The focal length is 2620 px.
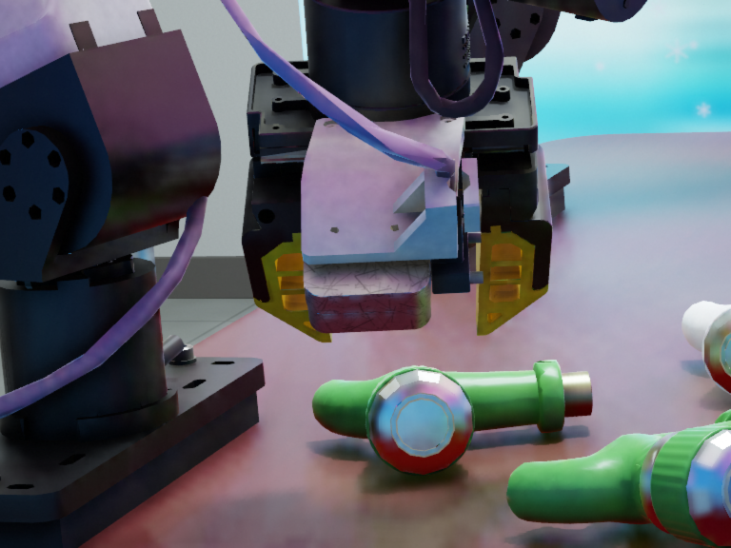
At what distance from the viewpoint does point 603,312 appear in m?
1.240

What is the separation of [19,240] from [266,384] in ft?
0.717

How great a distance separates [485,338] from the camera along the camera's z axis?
47.54 inches

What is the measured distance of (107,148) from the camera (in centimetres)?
94.0

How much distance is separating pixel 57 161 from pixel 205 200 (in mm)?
72

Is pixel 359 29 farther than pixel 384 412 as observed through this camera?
No

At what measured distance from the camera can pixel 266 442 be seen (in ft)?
3.469

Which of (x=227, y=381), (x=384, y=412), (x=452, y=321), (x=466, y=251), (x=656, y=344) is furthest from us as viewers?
(x=452, y=321)

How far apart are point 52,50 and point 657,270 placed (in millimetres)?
463

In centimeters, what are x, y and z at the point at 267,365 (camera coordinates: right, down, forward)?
(-4.4, 4.2, 118.9)

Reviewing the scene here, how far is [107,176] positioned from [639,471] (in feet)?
0.721

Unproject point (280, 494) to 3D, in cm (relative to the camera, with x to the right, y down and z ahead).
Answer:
(-3.2, 8.3, 98.3)

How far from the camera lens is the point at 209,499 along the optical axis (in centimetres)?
98.5

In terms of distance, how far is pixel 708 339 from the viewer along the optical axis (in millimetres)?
1054

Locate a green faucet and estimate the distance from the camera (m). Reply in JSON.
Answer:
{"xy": [407, 440], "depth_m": 0.974}

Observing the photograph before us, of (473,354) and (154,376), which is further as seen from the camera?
(473,354)

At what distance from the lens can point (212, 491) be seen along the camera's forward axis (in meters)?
0.994

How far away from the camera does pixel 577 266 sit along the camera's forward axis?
53.10 inches
